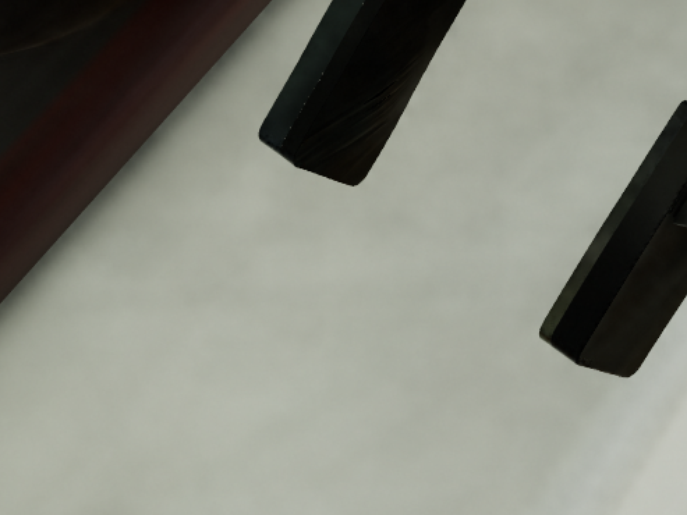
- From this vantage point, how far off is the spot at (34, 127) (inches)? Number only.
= 21.8
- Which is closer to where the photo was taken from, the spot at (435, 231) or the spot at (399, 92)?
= spot at (399, 92)
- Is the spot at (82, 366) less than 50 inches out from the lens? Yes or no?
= Yes.
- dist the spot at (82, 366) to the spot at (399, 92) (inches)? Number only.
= 3.7
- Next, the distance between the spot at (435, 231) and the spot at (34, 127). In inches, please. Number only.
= 2.7
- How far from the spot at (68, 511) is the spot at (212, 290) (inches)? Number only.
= 2.0
